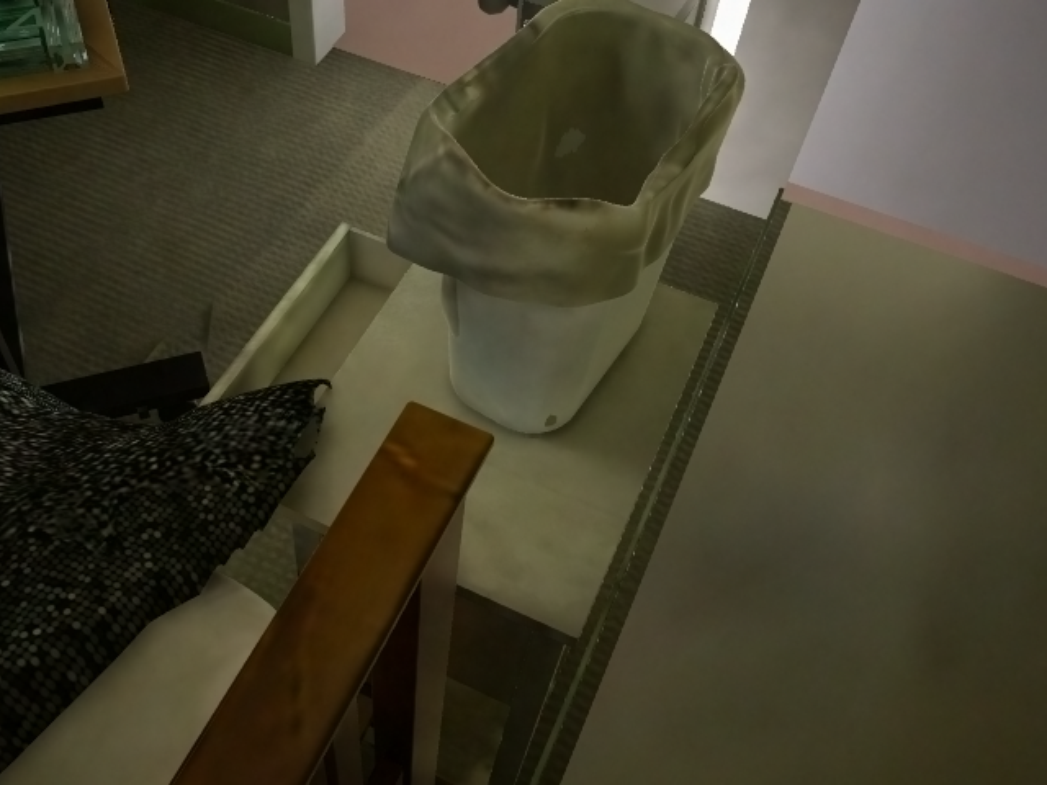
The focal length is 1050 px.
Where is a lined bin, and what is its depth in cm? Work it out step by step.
Position in the image: (596, 143)
Opposite edges: (450, 379), (638, 4)
Apparent size = √((638 - 450)² + (379 - 4)²) = 419 px
True size ≈ 34.9 cm
Depth = focal length × true size / apparent size = 1050 × 34.9 / 419 = 87.5 cm
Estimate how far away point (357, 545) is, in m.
0.631
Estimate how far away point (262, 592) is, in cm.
157.1
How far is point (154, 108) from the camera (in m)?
2.223
